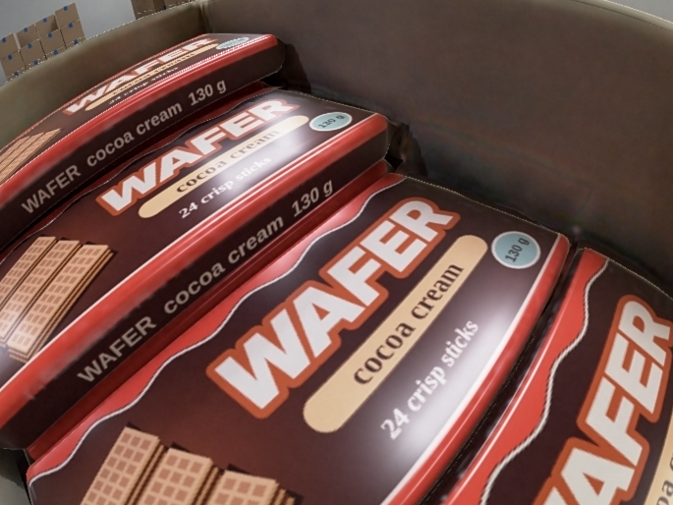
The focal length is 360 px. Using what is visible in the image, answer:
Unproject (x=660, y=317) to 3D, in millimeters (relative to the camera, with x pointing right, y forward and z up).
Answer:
(105, 82, -21)

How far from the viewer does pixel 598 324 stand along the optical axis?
0.085 meters

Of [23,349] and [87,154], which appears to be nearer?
[23,349]

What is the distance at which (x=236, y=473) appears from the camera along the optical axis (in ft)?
0.236

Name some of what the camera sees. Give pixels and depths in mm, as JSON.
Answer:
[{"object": "wafer pack", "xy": [380, 391], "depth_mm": 83}, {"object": "dark red snack box", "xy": [136, 95], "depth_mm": 132}]

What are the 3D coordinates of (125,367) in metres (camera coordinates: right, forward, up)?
(-0.068, 0.098, -0.037)

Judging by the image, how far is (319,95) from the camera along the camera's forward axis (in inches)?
7.40

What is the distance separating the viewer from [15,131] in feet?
0.505

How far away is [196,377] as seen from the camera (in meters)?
0.093

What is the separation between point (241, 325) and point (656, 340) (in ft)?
0.426

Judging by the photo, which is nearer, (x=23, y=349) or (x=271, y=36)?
(x=23, y=349)

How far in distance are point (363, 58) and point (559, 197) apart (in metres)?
0.107

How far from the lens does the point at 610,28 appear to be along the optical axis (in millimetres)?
73

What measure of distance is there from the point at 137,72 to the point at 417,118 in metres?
0.156

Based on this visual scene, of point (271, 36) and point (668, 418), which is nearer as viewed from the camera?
point (668, 418)

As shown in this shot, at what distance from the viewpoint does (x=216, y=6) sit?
19.7 cm

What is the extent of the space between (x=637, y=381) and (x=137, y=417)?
0.463ft

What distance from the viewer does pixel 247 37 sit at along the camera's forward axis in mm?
171
